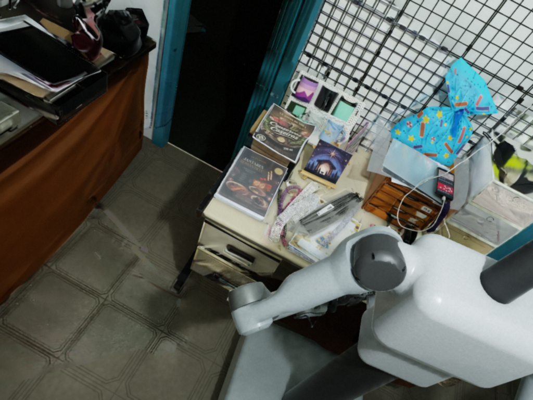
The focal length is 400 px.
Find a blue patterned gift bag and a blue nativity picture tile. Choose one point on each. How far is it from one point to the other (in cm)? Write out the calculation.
Blue patterned gift bag: at (451, 129), depth: about 155.8 cm
Blue nativity picture tile: at (322, 161), depth: about 169.8 cm
Offset in the image plane: about 49.2 cm
Depth offset = 169.8 - 155.8 = 14.0 cm
Distance = sqrt(offset in the image plane^2 + depth offset^2) = sqrt(49.2^2 + 14.0^2) = 51.2 cm
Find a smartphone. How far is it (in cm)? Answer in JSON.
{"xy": [441, 183], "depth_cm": 159.5}
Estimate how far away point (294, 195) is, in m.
1.66
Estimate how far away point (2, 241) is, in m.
1.61
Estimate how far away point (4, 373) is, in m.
1.62
